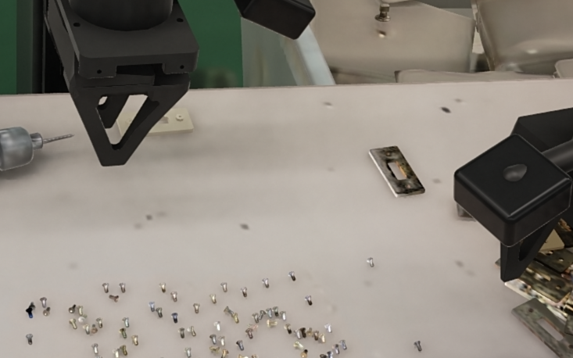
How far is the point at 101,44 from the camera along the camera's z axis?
2.380ft

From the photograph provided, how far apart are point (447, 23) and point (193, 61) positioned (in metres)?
1.012

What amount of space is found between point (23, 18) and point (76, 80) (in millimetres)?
702

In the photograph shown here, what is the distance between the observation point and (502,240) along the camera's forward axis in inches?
25.61

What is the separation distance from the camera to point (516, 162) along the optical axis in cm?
65.8

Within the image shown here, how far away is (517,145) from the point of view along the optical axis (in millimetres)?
665

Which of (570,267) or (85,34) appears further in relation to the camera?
(570,267)

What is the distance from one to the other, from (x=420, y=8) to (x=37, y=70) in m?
0.530

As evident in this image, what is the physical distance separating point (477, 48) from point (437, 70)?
24.4cm

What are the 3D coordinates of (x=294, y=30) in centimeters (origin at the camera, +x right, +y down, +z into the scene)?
(0.4, -8.5, 78.4)

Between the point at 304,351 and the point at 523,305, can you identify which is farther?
the point at 523,305

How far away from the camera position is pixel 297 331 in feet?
2.516

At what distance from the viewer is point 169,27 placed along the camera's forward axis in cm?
74.8

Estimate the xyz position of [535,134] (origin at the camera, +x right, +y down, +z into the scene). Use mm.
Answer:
(129, -23, 717)

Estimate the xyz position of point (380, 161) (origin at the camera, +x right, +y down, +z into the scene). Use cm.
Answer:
(6.1, -1.1, 89.1)

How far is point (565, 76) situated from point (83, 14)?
37.19 inches

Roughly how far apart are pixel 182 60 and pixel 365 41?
93.5 centimetres

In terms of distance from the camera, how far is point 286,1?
77.0 cm

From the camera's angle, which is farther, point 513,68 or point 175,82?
point 513,68

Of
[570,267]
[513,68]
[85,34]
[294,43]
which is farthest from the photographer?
[513,68]

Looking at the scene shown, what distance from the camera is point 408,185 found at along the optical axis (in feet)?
2.877

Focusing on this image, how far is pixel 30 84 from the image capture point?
1.419 meters

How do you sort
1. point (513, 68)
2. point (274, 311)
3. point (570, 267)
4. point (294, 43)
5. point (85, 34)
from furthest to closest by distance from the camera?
point (513, 68), point (294, 43), point (570, 267), point (274, 311), point (85, 34)
